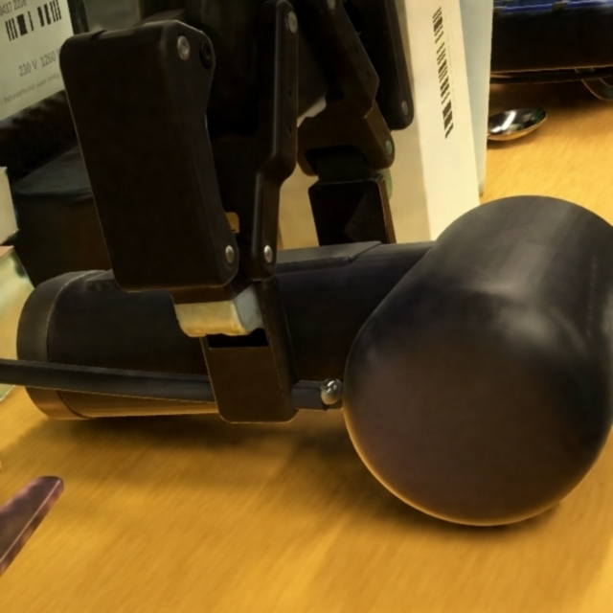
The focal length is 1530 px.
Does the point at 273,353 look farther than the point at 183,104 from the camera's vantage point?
Yes

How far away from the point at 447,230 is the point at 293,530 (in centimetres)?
8.8

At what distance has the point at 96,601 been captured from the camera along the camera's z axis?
355mm

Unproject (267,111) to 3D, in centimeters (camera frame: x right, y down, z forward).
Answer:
(-0.9, -4.6, 36.1)

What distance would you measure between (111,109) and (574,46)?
0.392m

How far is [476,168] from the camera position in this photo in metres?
0.600

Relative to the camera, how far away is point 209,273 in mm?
337

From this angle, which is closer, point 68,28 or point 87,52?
point 87,52

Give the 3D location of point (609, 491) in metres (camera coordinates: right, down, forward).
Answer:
(0.074, 0.045, 0.372)

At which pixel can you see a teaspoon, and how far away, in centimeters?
(505, 125), 69.8 centimeters

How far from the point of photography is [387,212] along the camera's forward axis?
43.8 cm

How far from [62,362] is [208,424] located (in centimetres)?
4.6

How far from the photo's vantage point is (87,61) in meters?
0.327

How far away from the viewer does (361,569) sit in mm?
353

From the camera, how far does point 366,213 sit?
437 millimetres

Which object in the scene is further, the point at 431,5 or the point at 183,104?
the point at 431,5

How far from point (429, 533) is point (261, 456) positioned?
6.8 cm

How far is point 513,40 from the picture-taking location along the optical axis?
0.696m
